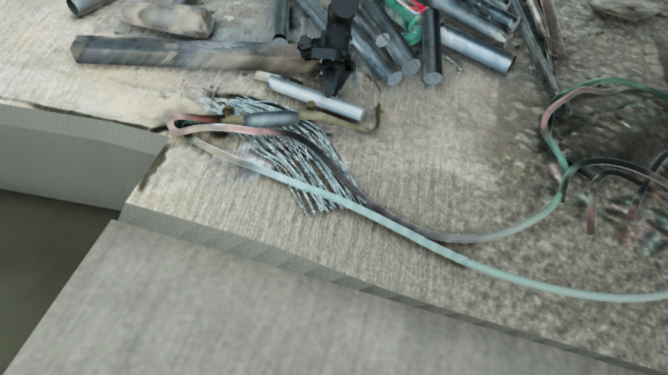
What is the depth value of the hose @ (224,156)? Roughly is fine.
about 96 cm
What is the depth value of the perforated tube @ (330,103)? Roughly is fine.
about 106 cm
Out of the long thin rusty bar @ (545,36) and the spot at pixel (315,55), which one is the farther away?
the long thin rusty bar @ (545,36)
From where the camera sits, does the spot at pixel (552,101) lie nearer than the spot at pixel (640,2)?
yep
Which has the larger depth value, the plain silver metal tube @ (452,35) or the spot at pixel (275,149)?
the plain silver metal tube @ (452,35)
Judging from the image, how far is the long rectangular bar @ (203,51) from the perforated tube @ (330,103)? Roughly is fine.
about 33 cm
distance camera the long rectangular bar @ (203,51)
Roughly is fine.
about 112 cm
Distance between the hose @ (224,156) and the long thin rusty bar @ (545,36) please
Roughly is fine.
about 91 cm
